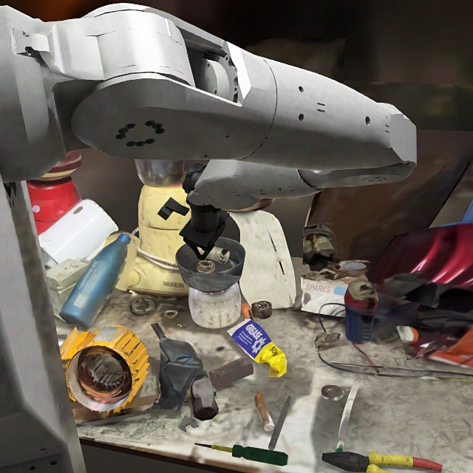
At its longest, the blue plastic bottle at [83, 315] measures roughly twenty-three centimetres.
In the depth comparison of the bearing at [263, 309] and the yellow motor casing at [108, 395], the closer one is the yellow motor casing.
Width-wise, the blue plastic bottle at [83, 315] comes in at eight centimetres.
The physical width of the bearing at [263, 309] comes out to five centimetres.
